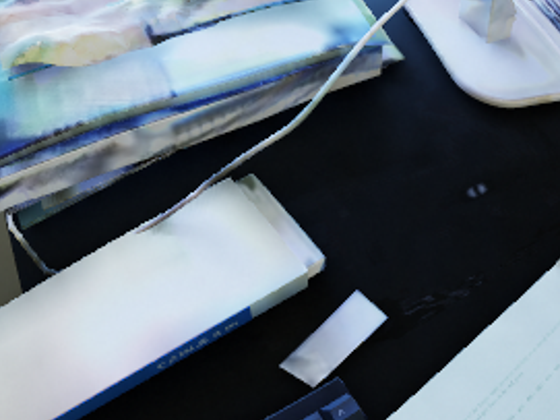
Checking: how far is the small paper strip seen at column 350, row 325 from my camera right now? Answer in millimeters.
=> 342 mm
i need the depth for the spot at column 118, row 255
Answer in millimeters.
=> 353 mm
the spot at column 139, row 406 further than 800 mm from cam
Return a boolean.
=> false
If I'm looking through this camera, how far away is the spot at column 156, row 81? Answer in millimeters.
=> 392 mm
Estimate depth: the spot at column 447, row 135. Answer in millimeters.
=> 424 mm
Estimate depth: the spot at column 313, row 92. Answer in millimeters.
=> 429 mm
